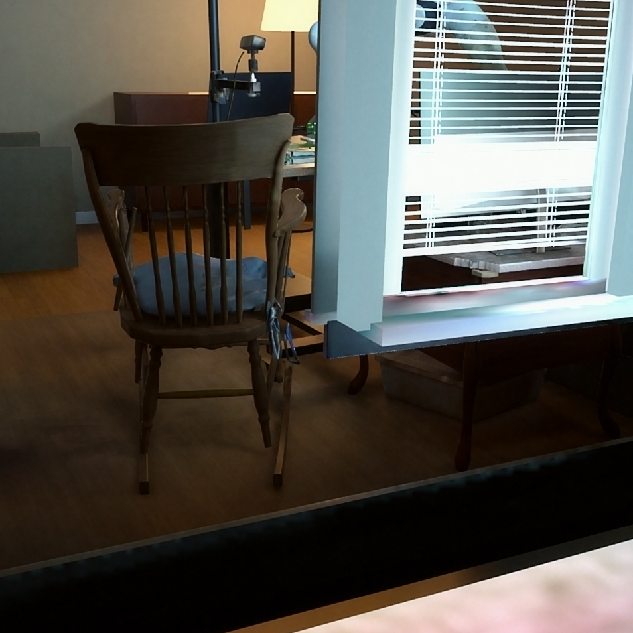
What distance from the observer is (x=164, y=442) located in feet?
8.12

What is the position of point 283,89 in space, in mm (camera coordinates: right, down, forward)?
(-131, -900, 3593)

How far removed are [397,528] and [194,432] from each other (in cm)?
72.1

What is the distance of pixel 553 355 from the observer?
2364 millimetres

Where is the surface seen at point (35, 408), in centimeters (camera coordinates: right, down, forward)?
(-84.4, 27.6, 270.7)

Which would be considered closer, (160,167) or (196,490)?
(160,167)

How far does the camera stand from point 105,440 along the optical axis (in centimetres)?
247.9

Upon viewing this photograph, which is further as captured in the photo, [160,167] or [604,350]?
[604,350]

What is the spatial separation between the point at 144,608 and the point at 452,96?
1365 mm

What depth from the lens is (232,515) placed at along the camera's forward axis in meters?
2.07

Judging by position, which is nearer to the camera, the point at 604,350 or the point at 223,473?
the point at 223,473

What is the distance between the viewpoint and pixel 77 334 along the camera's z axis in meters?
3.44

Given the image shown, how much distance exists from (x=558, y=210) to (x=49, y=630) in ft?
5.91

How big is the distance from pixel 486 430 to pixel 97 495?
1.10 metres

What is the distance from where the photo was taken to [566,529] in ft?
6.99

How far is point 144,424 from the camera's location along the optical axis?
7.700 feet

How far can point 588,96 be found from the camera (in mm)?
2392
